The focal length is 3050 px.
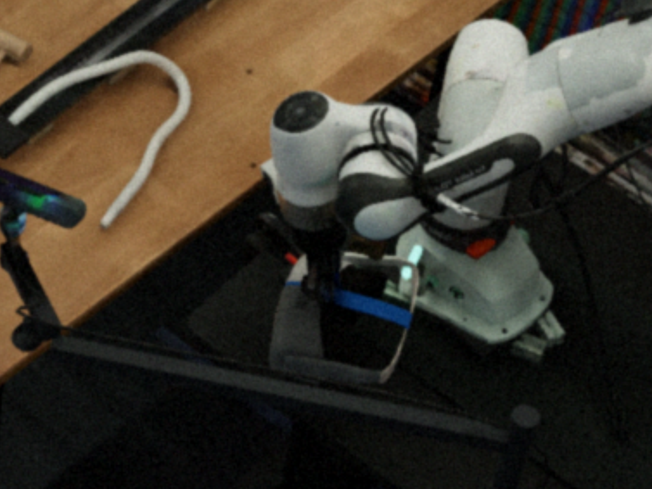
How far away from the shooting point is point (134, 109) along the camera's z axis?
14.420ft

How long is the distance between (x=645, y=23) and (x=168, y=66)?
0.957 m

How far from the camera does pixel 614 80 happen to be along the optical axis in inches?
142.36

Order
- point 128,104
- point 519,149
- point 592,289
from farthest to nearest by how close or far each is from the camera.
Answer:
point 128,104
point 592,289
point 519,149

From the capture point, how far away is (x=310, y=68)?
448.3cm

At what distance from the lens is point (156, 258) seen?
13.917ft

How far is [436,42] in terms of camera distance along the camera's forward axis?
178.89 inches

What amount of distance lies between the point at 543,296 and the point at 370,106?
539 mm

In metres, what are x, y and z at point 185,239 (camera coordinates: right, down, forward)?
(-0.197, -0.007, 4.278)

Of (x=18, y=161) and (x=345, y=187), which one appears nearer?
(x=345, y=187)

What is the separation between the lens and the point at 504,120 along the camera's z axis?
3647mm

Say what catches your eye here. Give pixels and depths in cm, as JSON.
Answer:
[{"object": "white rope", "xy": [161, 132], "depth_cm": 435.1}]

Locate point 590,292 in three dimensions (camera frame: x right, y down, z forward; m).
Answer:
(0.354, 0.065, 4.086)

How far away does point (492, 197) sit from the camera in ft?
13.194

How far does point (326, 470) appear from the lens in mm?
4682

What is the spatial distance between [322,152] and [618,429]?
2.107 feet

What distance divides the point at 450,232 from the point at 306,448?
70.4 cm

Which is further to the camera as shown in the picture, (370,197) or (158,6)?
(158,6)
